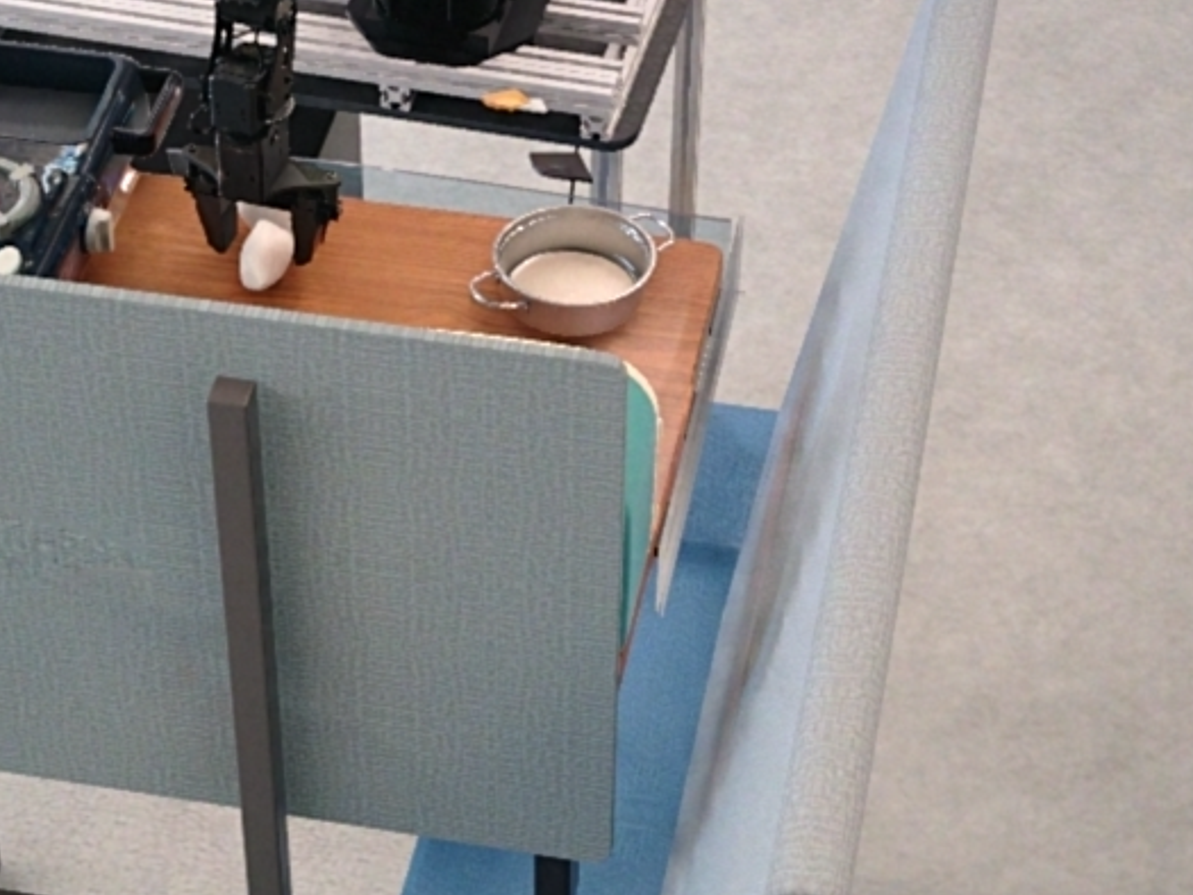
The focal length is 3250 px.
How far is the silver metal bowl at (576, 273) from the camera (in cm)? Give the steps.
True span ≈ 9.8 cm
Opposite edges: (507, 226), (642, 298)
Span in pixels = √((642 - 507)² + (298 - 226)²) = 153 px
Depth = focal length × true span / span in pixels = 3250 × 9.8 / 153 = 208.2 cm
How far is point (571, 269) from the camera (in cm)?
202.7
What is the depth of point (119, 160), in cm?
208.3
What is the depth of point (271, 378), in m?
1.63
